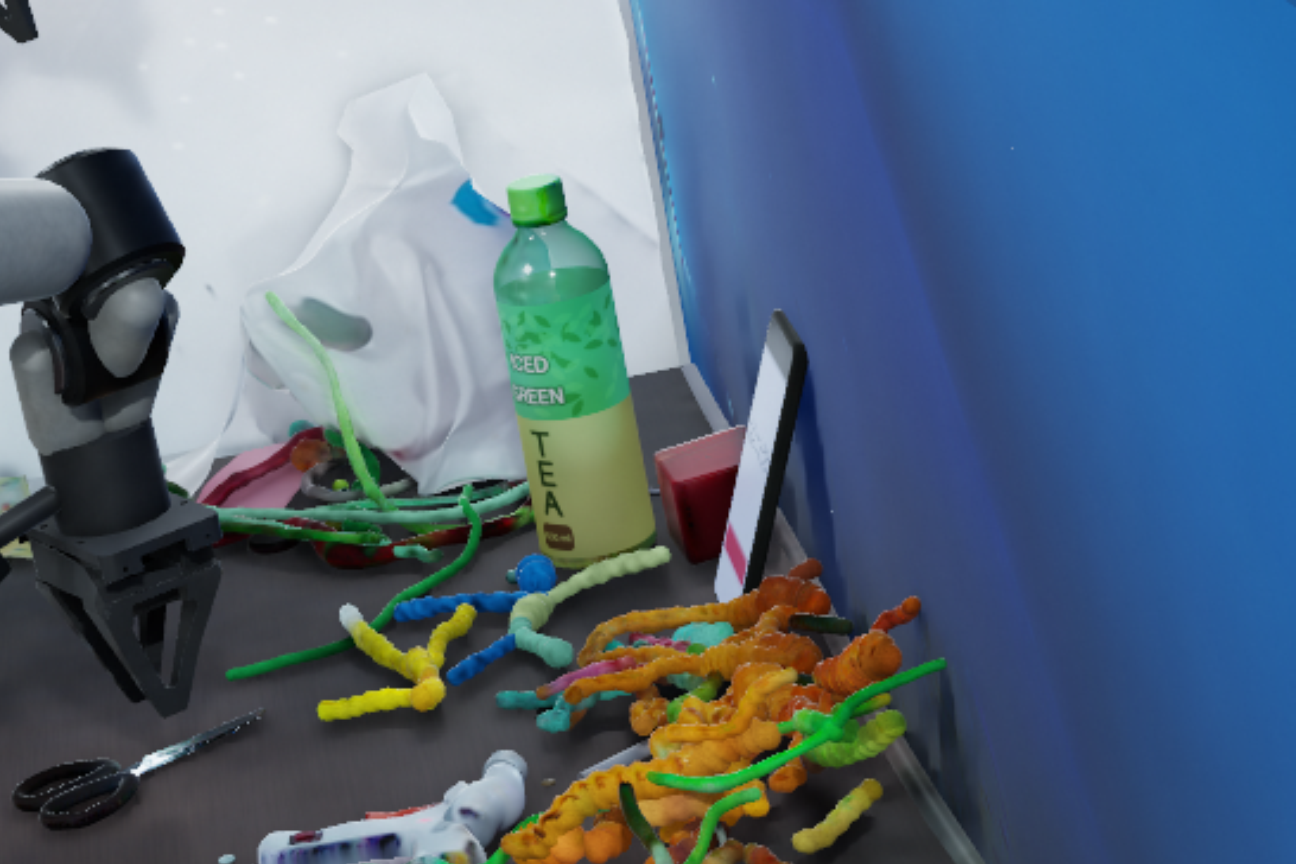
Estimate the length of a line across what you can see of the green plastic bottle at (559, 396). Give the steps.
True size: about 6.1 cm
Opposite edges: (515, 404), (628, 384)
Apparent size = sqrt((628 - 515)^2 + (404 - 384)^2) = 115 px
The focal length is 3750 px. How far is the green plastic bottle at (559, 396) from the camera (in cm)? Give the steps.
Distance = focal length * true size / apparent size = 3750 * 6.1 / 115 = 198.9 cm
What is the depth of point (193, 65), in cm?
224.4
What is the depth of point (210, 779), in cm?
185.4
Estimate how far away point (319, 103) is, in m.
2.254
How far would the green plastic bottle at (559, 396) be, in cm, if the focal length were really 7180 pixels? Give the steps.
Distance = focal length * true size / apparent size = 7180 * 6.1 / 115 = 380.9 cm
